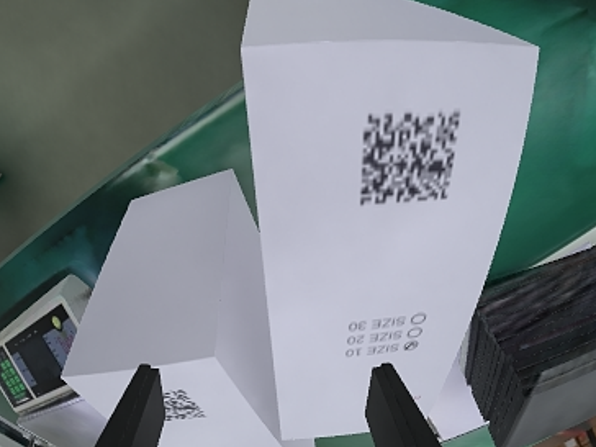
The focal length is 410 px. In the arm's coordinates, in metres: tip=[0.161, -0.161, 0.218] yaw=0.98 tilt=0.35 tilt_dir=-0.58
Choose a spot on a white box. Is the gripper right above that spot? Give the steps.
White box: at (339, 159)
Where the gripper would land: (259, 110)
Gap right in the image ~ 0.028 m
Gap up in the image ~ 0.061 m (as if seen from straight overhead; perspective puts the point's pixel below the landing spot)
Image right, in the arm's axes = (cos(yaw), sin(yaw)) = (cos(0.98), sin(0.98)) = (0.557, 0.830)
Image up, in the arm's axes = (-sin(yaw), cos(yaw)) = (-0.830, 0.557)
Move = gap right * image right + gap up * image up = 0.028 * (0.557, 0.830) + 0.061 * (-0.830, 0.557) = (-0.035, 0.057) m
Target = tip + move = (0.161, -0.161) + (-0.035, 0.057) = (0.126, -0.104) m
Length of the move = sqrt((-0.035)**2 + 0.057**2) = 0.067 m
Lined up (within 0.02 m)? 0.067 >= 0.02, so no
